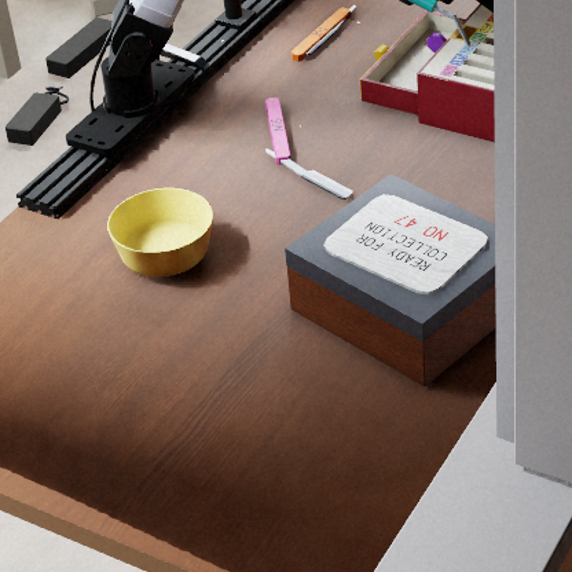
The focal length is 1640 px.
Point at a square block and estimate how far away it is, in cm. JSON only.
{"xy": [442, 322], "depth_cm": 163.7}
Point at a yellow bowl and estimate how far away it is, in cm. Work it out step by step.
Location: (134, 228)
Endpoints: (108, 232), (210, 232)
Apparent size = 210 - 108 = 102 px
Real size ≈ 11.7 cm
Depth = focal length × real size / apparent size = 1640 × 11.7 / 102 = 188.1 cm
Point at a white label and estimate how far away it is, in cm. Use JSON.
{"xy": [398, 223], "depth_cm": 174.3}
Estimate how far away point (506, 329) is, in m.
1.014
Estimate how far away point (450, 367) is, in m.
1.680
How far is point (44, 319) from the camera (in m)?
1.780
